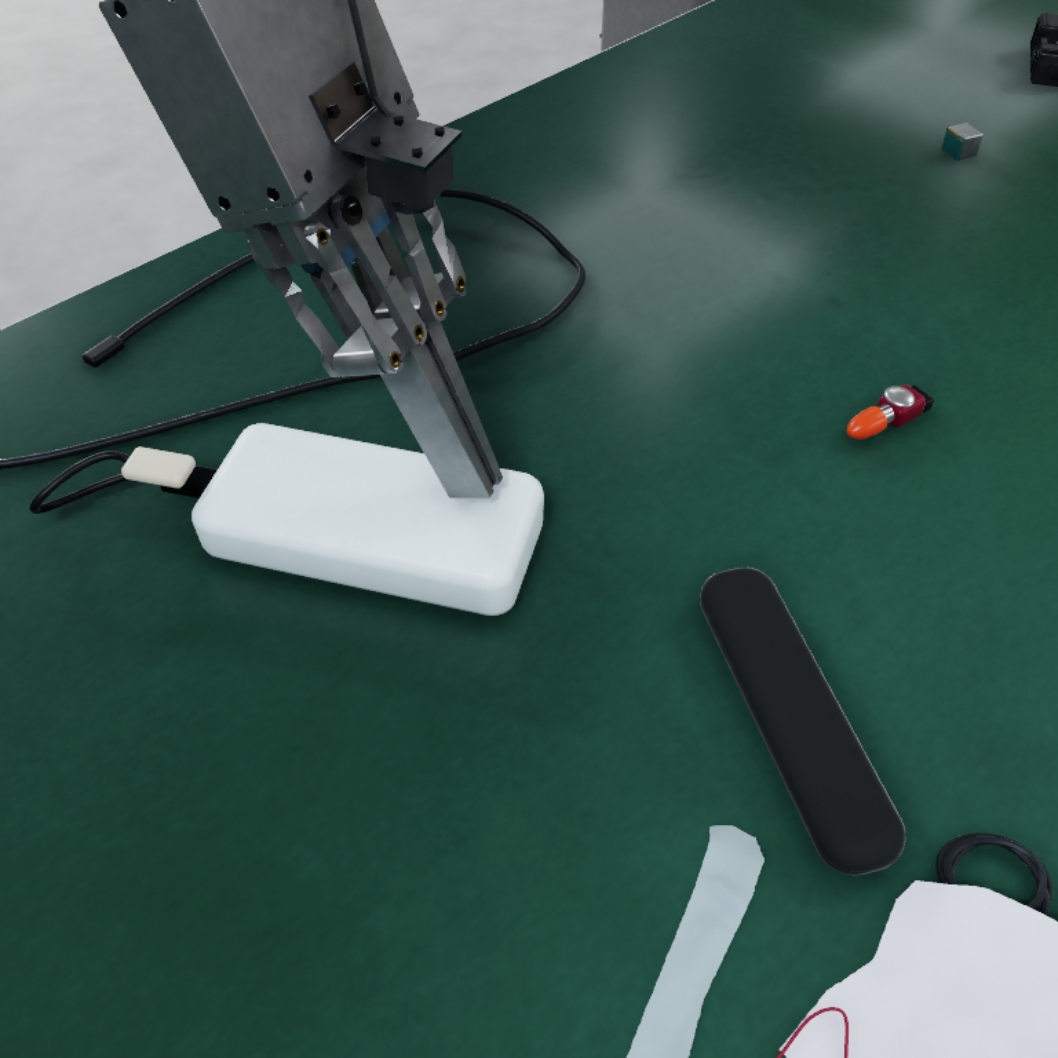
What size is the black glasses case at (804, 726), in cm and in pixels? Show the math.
True span ≈ 13.9 cm
Edge pixels: (726, 570), (876, 870)
Apparent span = √((876 − 726)² + (870 − 570)²) = 335 px
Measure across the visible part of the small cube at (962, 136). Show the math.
True span ≈ 2.6 cm
Edge pixels: (956, 161), (967, 122)
Apparent span = √((967 − 956)² + (161 − 122)²) = 41 px
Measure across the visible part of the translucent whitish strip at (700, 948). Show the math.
True span ≈ 1.8 cm
Edge pixels: (674, 939), (723, 957)
Apparent span = √((723 − 674)² + (957 − 939)²) = 52 px
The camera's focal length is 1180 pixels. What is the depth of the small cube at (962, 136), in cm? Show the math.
Depth = focal length × true span / apparent span = 1180 × 2.6 / 41 = 74.8 cm
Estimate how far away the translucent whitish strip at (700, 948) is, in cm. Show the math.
Depth = focal length × true span / apparent span = 1180 × 1.8 / 52 = 40.8 cm
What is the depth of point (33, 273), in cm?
195.6
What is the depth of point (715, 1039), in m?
0.391
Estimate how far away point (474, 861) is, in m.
0.434
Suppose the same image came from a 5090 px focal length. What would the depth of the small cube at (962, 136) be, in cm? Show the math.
Depth = focal length × true span / apparent span = 5090 × 2.6 / 41 = 322.8 cm
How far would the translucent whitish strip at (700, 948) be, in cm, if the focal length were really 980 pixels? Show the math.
Depth = focal length × true span / apparent span = 980 × 1.8 / 52 = 33.9 cm
